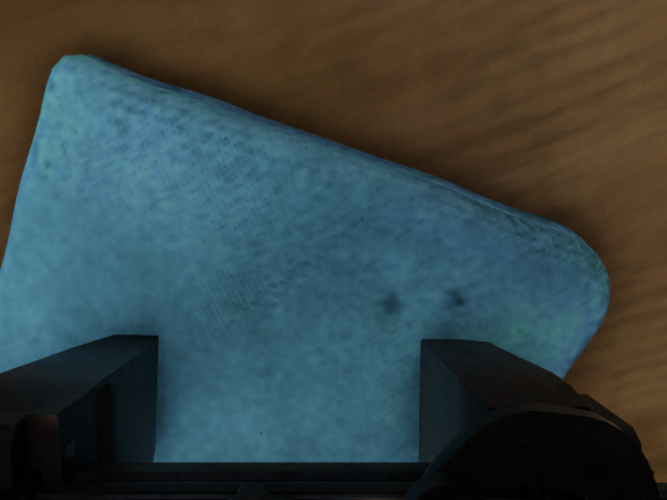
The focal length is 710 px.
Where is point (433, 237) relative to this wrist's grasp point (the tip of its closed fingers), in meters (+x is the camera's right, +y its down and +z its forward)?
(0.026, -0.031, -0.010)

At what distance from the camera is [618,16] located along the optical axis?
0.440 ft

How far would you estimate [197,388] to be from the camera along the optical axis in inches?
5.20

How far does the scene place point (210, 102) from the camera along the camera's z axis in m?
0.13

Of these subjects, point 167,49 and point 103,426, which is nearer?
point 103,426

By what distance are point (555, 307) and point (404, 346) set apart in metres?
0.03

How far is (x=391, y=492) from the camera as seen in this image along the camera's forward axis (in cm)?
8.9

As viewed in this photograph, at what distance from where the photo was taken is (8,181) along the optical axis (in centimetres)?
13.1

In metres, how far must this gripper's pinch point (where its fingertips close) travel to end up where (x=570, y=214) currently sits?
0.07

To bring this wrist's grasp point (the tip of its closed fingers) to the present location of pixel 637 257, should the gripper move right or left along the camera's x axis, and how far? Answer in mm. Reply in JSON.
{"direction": "right", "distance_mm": 68}

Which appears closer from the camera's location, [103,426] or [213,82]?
[103,426]

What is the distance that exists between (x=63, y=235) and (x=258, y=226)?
3.6 cm

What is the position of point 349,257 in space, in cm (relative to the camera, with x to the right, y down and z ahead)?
(0.3, 0.1, 12.6)

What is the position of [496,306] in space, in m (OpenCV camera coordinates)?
(0.029, 0.010, 0.131)

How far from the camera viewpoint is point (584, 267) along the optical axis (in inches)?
5.10

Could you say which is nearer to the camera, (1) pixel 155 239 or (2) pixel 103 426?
(2) pixel 103 426

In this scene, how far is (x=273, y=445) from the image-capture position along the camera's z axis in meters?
0.14

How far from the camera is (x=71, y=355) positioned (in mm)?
116

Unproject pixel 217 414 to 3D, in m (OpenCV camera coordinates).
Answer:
(-0.022, 0.031, 0.133)

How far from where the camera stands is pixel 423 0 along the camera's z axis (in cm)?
13.1

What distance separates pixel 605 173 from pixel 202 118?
0.254 feet

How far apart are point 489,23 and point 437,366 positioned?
0.06 metres
